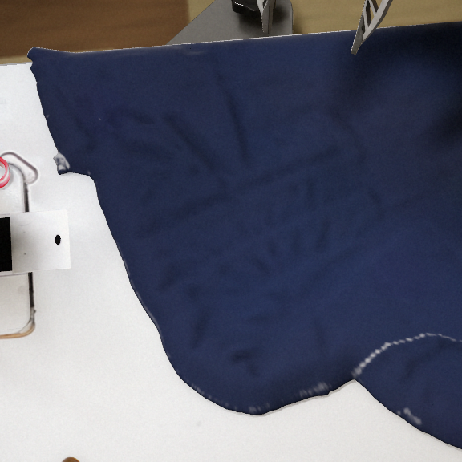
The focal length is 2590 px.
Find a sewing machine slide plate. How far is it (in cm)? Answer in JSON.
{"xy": [41, 250], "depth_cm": 238.0}
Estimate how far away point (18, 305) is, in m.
2.352
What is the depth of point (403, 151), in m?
2.423
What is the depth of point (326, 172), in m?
2.408
